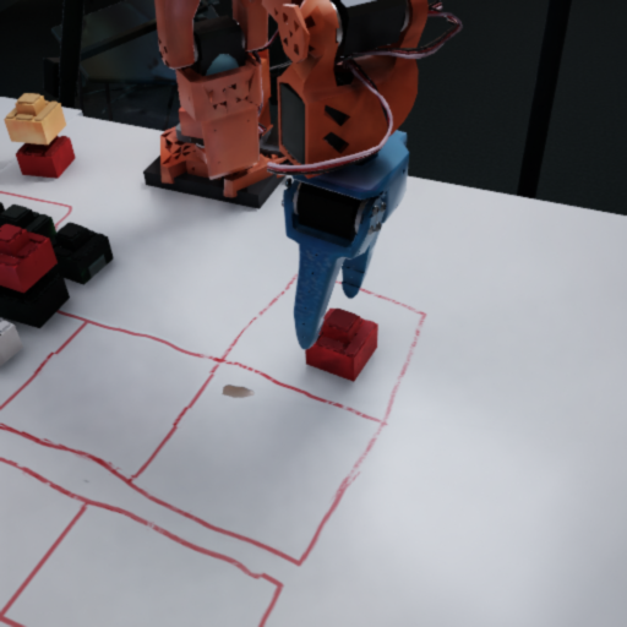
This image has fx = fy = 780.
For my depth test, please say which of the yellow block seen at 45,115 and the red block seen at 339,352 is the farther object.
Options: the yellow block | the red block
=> the yellow block
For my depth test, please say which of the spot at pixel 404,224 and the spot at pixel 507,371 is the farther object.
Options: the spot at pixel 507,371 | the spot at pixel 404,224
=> the spot at pixel 404,224
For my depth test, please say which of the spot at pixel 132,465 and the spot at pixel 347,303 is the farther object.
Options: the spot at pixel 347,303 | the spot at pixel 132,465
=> the spot at pixel 347,303
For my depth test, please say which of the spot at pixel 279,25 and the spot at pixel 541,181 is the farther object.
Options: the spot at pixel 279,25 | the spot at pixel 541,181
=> the spot at pixel 541,181
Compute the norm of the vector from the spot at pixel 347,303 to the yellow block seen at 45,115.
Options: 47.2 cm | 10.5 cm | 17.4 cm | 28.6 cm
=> 28.6 cm
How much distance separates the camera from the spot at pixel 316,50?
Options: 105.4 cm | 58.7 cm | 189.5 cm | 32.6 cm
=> 32.6 cm
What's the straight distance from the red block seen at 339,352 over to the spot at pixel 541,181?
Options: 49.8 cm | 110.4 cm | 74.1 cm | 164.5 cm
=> 164.5 cm
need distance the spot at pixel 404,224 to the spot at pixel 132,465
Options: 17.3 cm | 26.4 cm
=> 26.4 cm
